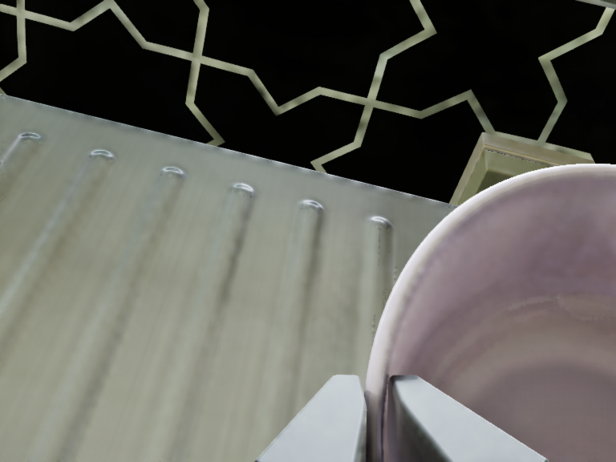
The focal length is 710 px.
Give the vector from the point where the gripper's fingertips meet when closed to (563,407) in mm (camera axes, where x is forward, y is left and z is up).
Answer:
(39, -44, -9)

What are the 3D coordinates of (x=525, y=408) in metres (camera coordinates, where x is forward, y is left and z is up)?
(0.145, -0.044, -0.036)

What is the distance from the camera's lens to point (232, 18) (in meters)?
0.41

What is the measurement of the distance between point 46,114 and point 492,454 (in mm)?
265

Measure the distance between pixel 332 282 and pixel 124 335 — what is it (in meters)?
0.08

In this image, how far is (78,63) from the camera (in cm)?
44.2

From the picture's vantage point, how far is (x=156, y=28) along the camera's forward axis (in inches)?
16.57

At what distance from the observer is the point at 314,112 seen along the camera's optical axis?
446 mm

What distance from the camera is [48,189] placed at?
26.3 centimetres

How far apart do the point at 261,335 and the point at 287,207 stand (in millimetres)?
68

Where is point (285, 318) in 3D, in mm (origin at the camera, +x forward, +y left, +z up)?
(241, 8, -30)

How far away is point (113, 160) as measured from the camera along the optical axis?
0.28 metres

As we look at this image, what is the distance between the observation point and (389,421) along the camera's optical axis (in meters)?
0.10

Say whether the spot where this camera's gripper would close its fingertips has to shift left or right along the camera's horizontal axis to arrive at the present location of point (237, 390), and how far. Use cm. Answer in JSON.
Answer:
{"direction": "left", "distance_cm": 3.1}

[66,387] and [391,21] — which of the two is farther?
[391,21]

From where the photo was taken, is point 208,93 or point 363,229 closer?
point 363,229

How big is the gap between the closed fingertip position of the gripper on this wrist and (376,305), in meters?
0.15

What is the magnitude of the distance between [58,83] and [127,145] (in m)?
0.19

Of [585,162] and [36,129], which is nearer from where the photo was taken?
[36,129]

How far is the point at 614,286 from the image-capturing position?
0.16 meters

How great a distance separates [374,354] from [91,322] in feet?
0.47

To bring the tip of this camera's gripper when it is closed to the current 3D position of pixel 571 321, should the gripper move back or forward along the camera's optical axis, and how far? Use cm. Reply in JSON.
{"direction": "forward", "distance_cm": 4.8}

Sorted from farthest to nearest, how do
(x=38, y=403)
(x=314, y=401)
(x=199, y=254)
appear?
(x=199, y=254) > (x=38, y=403) > (x=314, y=401)

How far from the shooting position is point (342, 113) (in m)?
0.44

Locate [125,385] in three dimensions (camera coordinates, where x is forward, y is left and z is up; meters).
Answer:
(0.210, 0.054, -0.045)

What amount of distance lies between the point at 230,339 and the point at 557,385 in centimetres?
11.2

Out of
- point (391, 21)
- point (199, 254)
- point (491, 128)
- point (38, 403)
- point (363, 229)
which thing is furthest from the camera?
point (491, 128)
